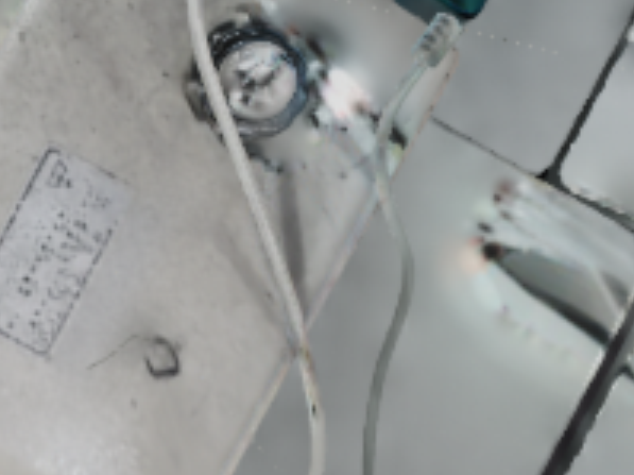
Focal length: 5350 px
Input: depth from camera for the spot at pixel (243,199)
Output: Approximately 1.41 m.
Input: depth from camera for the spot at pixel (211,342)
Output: Approximately 1.40 m.
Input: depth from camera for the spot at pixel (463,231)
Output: Approximately 1.63 m.
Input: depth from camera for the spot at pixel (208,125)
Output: Approximately 1.41 m.
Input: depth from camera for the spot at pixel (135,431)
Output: Approximately 1.40 m.
